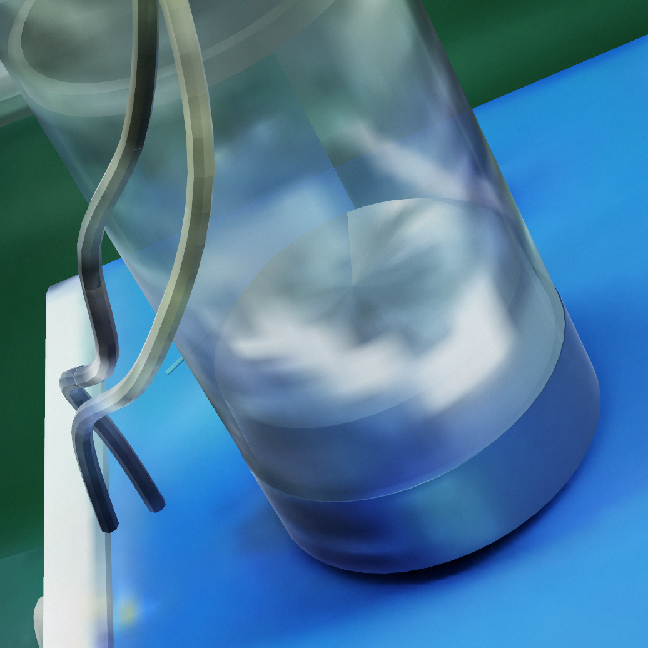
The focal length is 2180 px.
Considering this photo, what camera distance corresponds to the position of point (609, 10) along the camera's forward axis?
0.792 meters

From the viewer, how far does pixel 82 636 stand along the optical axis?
0.477m

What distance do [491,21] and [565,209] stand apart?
0.311 m

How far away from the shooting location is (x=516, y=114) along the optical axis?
22.09 inches

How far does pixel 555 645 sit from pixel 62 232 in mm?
453

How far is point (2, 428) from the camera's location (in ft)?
2.491

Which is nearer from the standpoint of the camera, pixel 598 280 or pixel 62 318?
pixel 598 280

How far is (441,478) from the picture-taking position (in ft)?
1.409

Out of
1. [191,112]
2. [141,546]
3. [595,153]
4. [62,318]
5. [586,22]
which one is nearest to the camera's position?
[191,112]

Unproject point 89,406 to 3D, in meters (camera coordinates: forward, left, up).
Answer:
(0.400, 0.043, -0.015)

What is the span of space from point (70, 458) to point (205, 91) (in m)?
0.219

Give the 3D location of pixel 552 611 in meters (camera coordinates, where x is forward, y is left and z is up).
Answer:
(0.426, -0.045, -0.056)

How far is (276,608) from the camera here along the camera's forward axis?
1.508ft

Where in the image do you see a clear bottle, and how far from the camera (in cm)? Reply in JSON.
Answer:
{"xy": [384, 217], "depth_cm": 39.7}

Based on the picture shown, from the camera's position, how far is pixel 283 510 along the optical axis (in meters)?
0.453

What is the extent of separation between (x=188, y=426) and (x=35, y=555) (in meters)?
0.197

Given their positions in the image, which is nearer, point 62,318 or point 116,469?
point 116,469

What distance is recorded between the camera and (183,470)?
0.508 m
